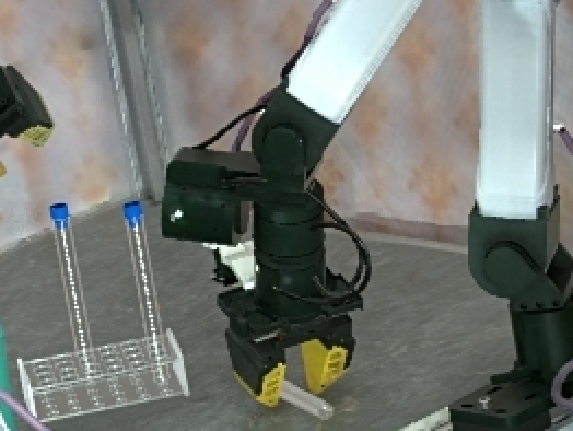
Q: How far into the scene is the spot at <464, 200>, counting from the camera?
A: ~4.63 m
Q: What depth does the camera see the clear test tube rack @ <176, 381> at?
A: ~4.31 m
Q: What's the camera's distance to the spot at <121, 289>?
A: ~4.59 m
